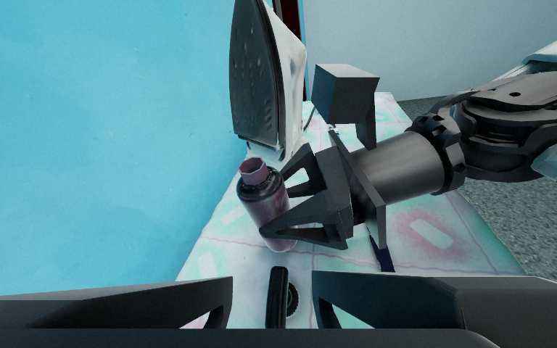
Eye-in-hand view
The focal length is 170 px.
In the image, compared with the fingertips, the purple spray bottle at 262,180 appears higher.
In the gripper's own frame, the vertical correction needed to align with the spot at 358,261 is 25 millimetres down.
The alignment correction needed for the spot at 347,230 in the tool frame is 57 millimetres to the right and 21 millimetres up.
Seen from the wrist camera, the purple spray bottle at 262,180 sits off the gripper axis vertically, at 59 millimetres up.
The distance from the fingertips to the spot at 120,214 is 199 millimetres.
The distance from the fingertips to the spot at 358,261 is 144 millimetres.
